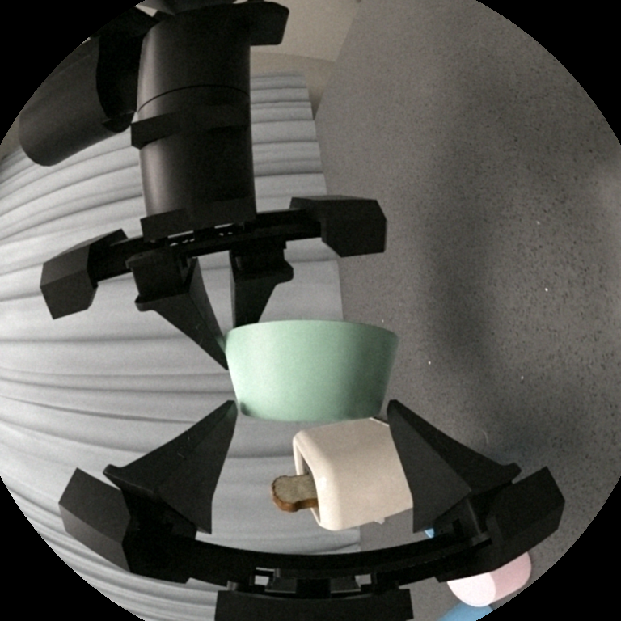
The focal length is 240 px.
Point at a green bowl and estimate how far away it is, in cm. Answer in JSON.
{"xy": [361, 368], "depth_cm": 11.0}
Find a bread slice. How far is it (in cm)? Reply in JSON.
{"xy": [293, 496], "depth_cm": 28.5}
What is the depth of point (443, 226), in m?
0.247
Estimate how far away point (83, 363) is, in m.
0.471
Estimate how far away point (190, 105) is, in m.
0.061
